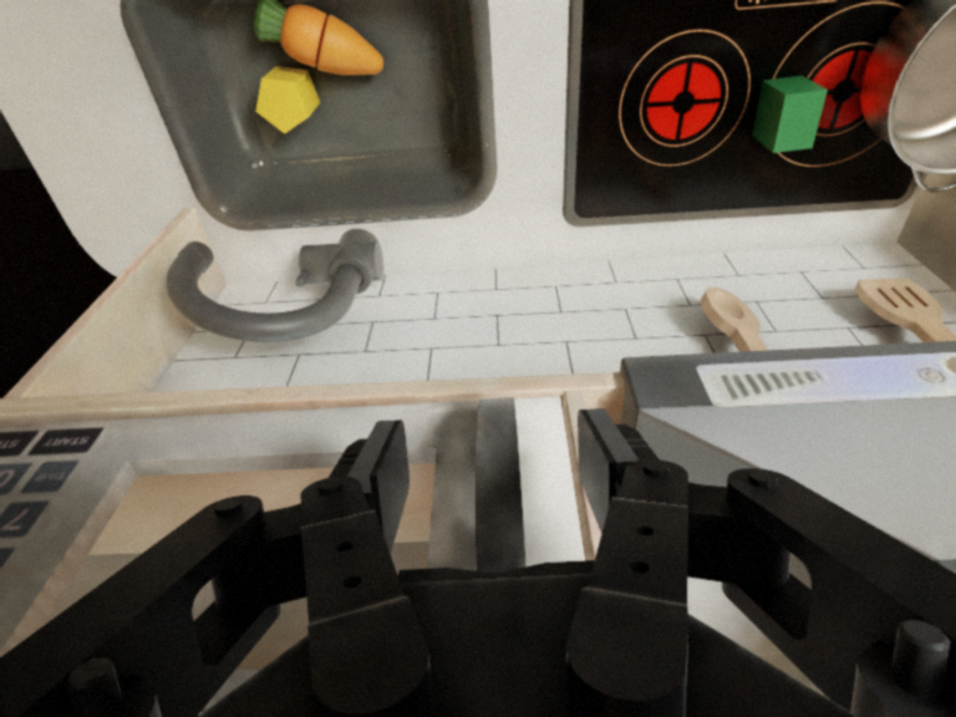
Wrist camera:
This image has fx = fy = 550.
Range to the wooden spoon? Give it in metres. 0.388
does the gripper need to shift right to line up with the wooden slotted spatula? Yes.
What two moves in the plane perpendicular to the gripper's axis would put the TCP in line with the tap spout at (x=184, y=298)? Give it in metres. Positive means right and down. -0.196, -0.012
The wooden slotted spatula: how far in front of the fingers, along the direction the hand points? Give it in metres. 0.212
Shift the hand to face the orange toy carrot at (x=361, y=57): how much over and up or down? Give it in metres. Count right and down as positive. -0.092, -0.176
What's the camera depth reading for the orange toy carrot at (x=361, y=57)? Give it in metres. 0.406
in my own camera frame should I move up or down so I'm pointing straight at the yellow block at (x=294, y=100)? up
